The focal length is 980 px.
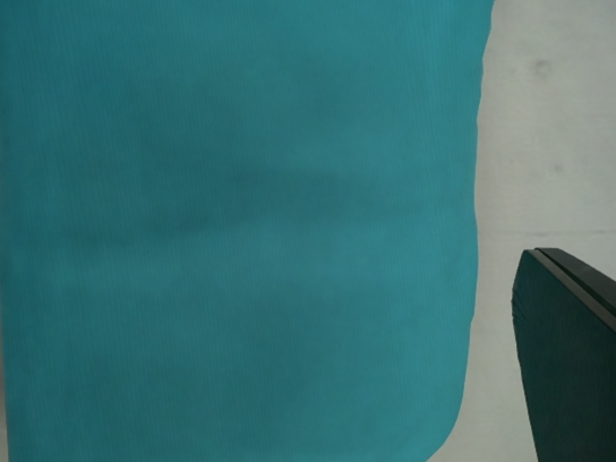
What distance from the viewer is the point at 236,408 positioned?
0.219 metres

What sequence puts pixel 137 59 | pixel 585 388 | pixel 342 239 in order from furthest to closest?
pixel 342 239, pixel 137 59, pixel 585 388

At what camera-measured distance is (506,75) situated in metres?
0.239

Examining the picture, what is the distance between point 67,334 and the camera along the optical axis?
0.676 ft

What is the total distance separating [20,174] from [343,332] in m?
0.077

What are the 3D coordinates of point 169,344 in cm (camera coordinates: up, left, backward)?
(-2.5, 3.0, -21.0)

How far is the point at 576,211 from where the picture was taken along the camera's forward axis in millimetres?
255

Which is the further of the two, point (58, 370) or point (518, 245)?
point (518, 245)

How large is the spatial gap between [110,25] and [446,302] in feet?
0.311

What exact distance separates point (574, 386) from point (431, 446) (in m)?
0.117

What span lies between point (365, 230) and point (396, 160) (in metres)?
0.018

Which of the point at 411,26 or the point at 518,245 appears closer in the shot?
the point at 411,26

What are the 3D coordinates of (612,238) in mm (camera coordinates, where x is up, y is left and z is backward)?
(-2, -79, -259)

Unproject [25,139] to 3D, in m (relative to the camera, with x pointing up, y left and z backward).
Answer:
(0.018, 0.056, -0.191)

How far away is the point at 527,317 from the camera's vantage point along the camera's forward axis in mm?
145

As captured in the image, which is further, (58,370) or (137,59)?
(58,370)

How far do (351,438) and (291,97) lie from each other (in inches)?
3.22

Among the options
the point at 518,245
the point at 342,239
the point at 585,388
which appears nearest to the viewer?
the point at 585,388

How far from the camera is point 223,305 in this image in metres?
0.210

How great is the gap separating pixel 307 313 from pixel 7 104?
7.7cm

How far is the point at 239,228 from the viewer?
0.204 m

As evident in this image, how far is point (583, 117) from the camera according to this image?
0.244 m

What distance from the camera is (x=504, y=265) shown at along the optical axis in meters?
0.261
